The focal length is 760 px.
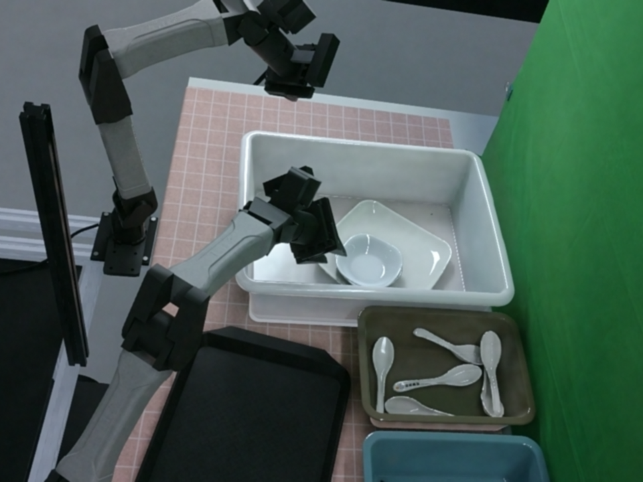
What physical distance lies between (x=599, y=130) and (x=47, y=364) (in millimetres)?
1020

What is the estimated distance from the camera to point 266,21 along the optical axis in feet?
4.126

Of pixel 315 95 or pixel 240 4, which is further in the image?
pixel 315 95

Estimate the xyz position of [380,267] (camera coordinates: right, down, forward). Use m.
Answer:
(0.118, 0.053, 1.535)

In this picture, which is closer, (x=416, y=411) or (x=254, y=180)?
(x=416, y=411)

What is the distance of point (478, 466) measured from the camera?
128.2 cm

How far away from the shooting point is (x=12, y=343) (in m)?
1.389

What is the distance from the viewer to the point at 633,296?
40.41 inches

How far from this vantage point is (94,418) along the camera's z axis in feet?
3.456

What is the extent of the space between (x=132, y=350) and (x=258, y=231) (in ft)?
0.821

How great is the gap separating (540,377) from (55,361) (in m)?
0.857

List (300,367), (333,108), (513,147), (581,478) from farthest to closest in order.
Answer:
(333,108)
(513,147)
(300,367)
(581,478)

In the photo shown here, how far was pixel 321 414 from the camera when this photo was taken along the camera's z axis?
1334 mm

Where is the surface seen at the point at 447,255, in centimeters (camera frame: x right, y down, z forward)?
(26.2, 3.0, 157.5)

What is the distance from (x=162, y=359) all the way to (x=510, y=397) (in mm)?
653

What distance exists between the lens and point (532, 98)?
4.850 feet

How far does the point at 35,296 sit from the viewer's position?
4.786 ft
